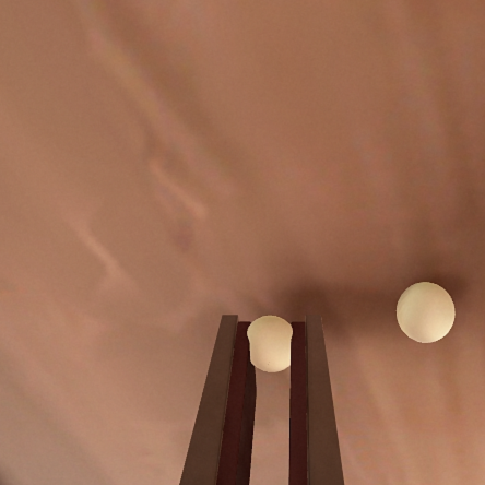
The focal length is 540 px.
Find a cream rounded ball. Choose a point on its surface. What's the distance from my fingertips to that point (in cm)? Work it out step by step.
Where the fingertips would meet: pixel (272, 357), depth: about 12.2 cm
Cream rounded ball: pixel (271, 346), depth: about 10.8 cm
Forward = object depth - fingertip depth = 10.8 - 12.2 = -1.4 cm
Right of the fingertips: about 0.0 cm
Down from the fingertips: about -0.5 cm
Distance = sqrt(forward^2 + right^2 + down^2) = sqrt((-1.4)^2 + 0.0^2 + (-0.5)^2) = 1.5 cm
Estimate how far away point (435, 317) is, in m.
0.12
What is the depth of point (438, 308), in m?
0.12
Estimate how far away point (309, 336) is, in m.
0.11
